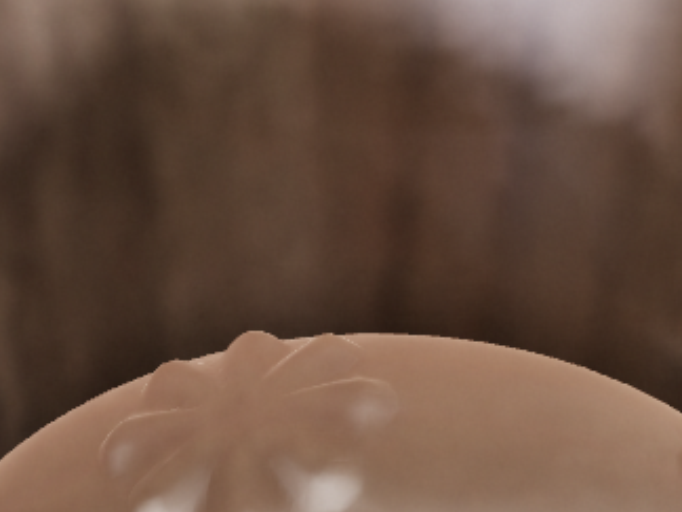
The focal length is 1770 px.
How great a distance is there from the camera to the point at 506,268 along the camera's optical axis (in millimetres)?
99

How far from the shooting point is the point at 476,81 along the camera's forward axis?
0.09m

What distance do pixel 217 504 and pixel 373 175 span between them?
2.5cm

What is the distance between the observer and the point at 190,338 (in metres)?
0.10

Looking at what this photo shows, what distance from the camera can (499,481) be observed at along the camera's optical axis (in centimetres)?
7.5

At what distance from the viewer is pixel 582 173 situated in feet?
0.31

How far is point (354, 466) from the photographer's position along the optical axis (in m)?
0.07

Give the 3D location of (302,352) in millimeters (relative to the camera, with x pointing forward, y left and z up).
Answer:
(79, 2, -4)

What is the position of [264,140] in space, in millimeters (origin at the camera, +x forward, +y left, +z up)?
(93, 4, 6)

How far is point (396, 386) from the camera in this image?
7.8 centimetres

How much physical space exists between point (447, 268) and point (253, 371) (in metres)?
0.02

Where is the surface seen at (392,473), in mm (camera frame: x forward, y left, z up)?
(75, -2, -9)

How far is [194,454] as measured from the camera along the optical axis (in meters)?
0.08

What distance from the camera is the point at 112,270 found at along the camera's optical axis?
99mm
